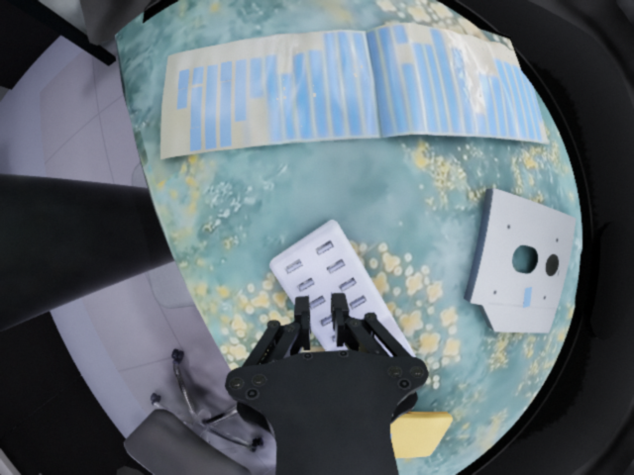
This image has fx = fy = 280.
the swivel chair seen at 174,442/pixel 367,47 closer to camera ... Pixel 367,47
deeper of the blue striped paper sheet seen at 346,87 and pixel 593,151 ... The blue striped paper sheet seen at 346,87
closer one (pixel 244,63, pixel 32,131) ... Pixel 244,63
